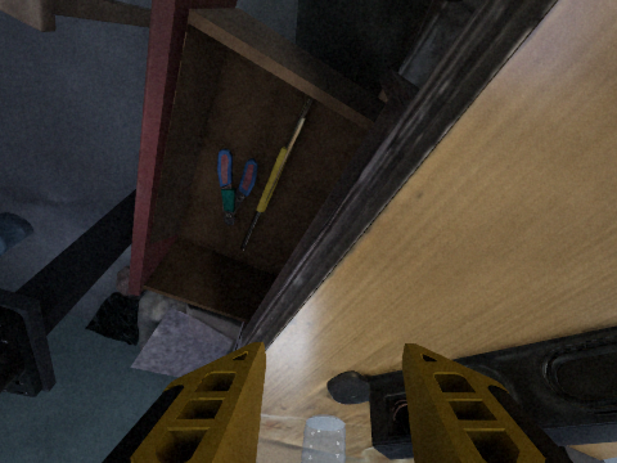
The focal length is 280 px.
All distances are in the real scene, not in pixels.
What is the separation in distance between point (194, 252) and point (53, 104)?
0.943 m

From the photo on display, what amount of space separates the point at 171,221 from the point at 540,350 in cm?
50.6

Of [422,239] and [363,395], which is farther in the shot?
[363,395]

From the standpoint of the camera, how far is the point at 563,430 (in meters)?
0.203

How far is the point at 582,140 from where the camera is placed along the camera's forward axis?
0.134 m

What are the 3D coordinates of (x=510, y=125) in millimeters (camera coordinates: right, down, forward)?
(104, -54, 134)

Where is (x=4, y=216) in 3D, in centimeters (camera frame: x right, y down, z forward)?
(-134.9, -6.6, 135.8)

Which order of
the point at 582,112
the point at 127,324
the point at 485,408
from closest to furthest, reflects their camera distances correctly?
the point at 485,408, the point at 582,112, the point at 127,324

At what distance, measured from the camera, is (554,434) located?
0.209 m

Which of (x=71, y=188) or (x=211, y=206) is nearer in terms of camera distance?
(x=211, y=206)

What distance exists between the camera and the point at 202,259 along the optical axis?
55.6 cm

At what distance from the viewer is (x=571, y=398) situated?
0.207 m

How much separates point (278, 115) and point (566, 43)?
330 millimetres

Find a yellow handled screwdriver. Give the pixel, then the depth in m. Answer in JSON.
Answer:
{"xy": [261, 208], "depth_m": 0.484}

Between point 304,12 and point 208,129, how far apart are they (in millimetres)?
571

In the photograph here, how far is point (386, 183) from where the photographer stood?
6.60 inches

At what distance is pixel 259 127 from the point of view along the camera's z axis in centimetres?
40.8

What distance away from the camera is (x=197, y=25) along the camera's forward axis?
23.8cm
